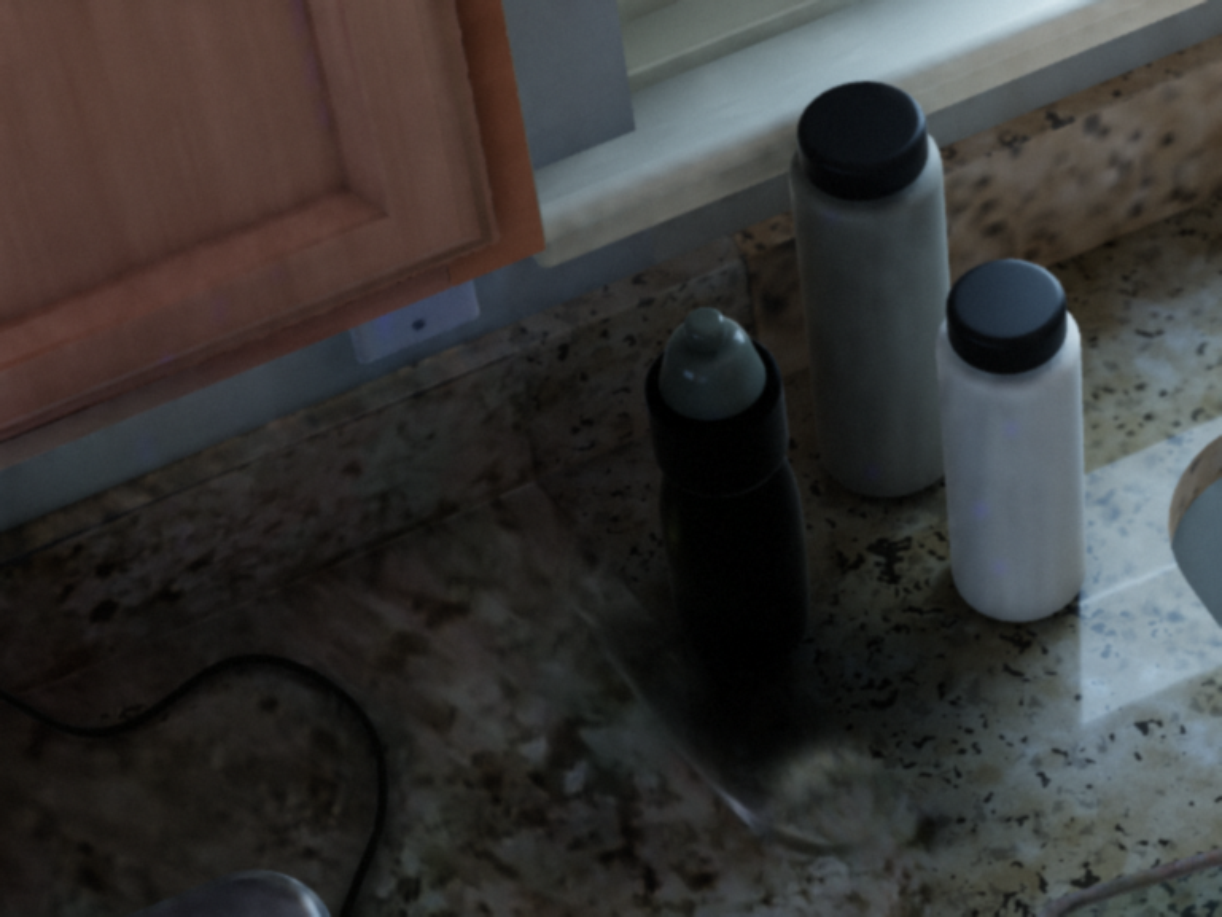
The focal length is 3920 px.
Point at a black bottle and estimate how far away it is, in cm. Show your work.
Position in the image: (732, 548)
Edge pixels: (659, 518), (799, 498)
Span in pixels = sqrt((799 - 659)^2 + (518 - 498)^2) = 141 px
True span: about 7.1 cm
Depth = focal length * true span / span in pixels = 3920 * 7.1 / 141 = 197.4 cm
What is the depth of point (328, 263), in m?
1.501
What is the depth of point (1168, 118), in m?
2.129
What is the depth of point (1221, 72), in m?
2.121
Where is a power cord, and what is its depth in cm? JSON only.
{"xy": [231, 661], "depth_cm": 205.4}
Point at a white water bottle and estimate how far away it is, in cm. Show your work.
Position in the image: (1041, 472)
Edge pixels: (945, 470), (1083, 465)
Span in pixels = sqrt((1083 - 945)^2 + (470 - 465)^2) = 138 px
True span: about 6.8 cm
Depth = focal length * true span / span in pixels = 3920 * 6.8 / 138 = 193.2 cm
